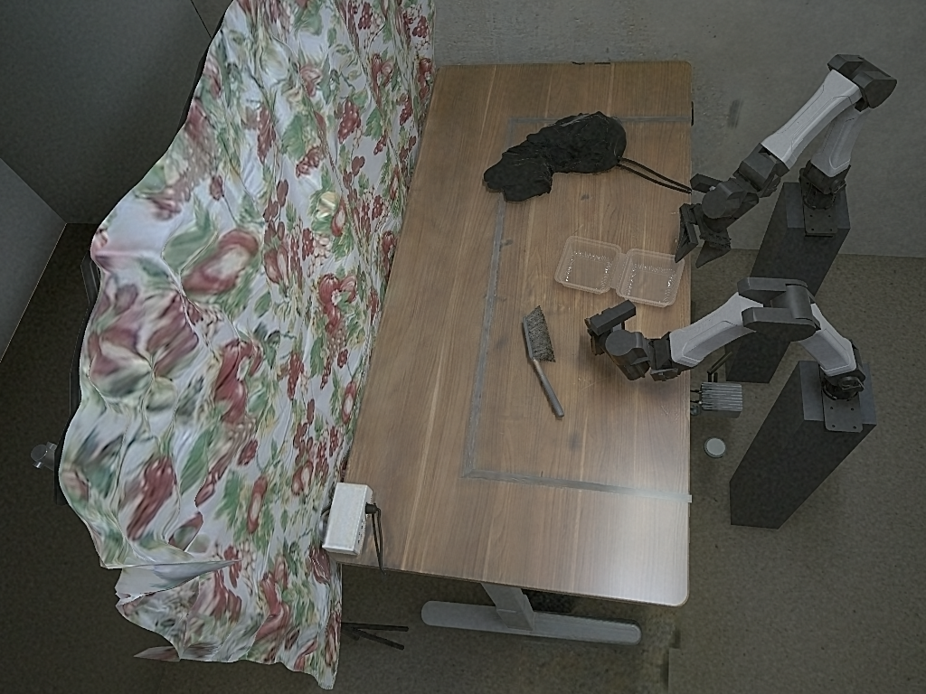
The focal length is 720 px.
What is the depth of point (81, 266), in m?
0.861
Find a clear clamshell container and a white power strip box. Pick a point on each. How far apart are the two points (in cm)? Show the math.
Clear clamshell container: at (642, 284), depth ≈ 171.4 cm
White power strip box: at (344, 535), depth ≈ 148.7 cm
Difference in the image plane ≈ 86.1 cm
Depth difference = 171.4 - 148.7 = 22.7 cm
Distance = sqrt(difference in the image plane^2 + depth difference^2) = sqrt(86.1^2 + 22.7^2) = 89.0 cm
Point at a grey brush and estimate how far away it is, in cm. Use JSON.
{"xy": [542, 342], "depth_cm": 164.7}
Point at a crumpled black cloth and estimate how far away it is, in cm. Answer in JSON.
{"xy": [590, 142], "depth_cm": 186.9}
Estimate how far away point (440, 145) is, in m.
2.024
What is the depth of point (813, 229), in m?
1.700
